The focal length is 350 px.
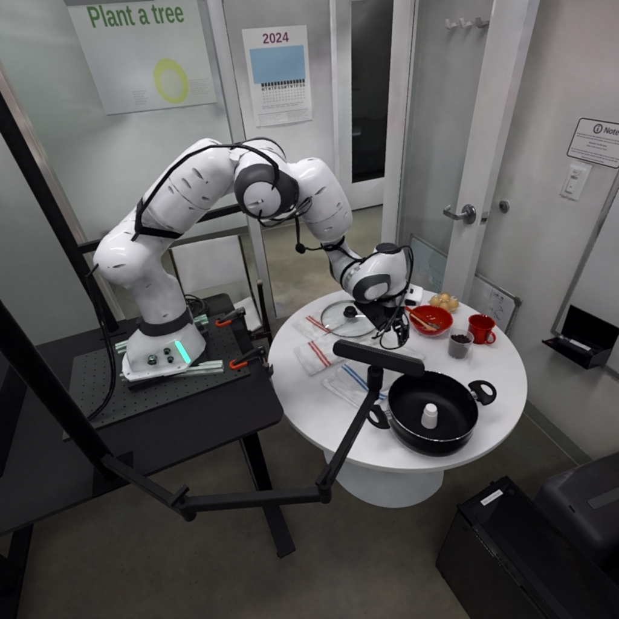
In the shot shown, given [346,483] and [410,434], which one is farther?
[346,483]

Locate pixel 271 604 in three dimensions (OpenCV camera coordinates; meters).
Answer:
(-0.138, 1.081, 1.290)

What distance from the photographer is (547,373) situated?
166.2cm

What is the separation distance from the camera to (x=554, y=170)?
1392 millimetres

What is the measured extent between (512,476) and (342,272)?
4.451 feet

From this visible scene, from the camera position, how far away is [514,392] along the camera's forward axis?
1.120m

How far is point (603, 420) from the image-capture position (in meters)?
1.454

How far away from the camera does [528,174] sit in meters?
1.501

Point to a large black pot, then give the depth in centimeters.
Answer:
[408,396], 112.4 centimeters

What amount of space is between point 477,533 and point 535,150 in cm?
143.6

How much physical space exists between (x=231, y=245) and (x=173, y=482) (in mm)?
1325

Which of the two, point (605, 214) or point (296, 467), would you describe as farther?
point (296, 467)

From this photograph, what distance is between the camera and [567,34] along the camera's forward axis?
48.27 inches

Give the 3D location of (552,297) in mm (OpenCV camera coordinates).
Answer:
(1061, -54, 1536)

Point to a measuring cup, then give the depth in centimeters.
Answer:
[456, 350], 122.1 centimeters

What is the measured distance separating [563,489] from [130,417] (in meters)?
1.367

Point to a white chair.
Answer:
(205, 255)

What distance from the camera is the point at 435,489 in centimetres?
157.7

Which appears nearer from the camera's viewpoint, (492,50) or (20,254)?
(492,50)

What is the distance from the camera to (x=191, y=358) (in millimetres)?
952

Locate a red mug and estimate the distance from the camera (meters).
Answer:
[480, 333], 1.268 meters
